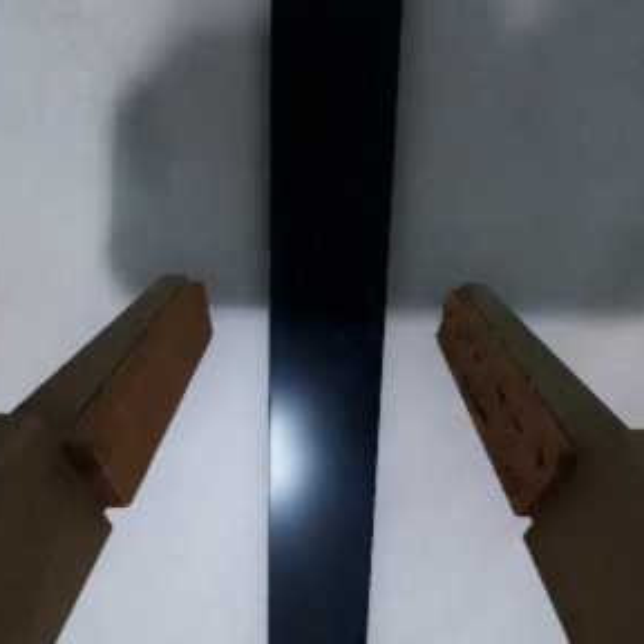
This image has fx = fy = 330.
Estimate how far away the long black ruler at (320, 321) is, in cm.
8.2
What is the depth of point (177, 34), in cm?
7.8
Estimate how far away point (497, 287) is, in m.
0.087
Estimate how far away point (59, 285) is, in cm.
8.6
